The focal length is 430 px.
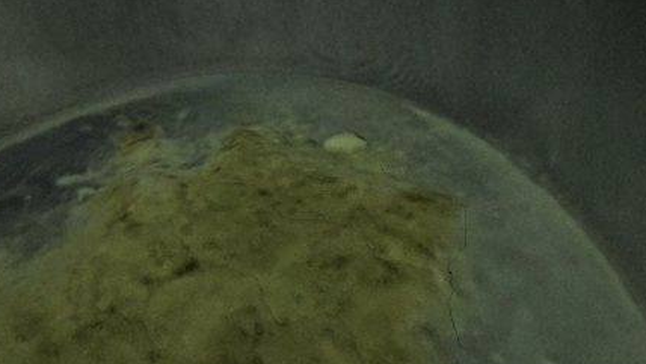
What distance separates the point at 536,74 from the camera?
104 millimetres

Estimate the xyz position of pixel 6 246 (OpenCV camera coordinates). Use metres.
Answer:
(-0.075, 0.015, 0.106)

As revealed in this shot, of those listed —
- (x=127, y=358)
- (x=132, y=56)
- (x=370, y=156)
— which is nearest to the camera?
(x=127, y=358)

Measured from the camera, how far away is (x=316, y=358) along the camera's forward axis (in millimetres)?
78

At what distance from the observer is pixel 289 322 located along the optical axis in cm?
8.4

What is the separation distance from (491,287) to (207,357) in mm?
58

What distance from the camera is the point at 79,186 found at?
11.8cm

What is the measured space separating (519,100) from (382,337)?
7.0 cm

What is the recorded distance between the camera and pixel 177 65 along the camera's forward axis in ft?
0.488

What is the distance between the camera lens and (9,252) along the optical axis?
0.105 metres

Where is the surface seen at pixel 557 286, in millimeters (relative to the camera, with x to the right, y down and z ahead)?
(49, 22, 87)

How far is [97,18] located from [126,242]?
77 millimetres

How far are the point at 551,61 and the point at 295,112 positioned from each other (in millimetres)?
71

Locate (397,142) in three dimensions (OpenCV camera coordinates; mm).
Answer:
(21, -11, 120)

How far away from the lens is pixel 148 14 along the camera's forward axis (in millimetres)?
139

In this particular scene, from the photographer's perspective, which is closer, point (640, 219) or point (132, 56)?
point (640, 219)

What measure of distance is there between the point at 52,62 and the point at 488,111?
5.15 inches

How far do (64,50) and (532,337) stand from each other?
149 millimetres

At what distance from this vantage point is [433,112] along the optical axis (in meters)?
0.128

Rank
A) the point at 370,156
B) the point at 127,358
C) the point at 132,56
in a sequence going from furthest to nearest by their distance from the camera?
the point at 132,56 > the point at 370,156 > the point at 127,358

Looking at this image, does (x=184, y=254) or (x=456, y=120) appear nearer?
(x=184, y=254)

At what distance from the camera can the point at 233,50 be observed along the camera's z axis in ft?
0.483
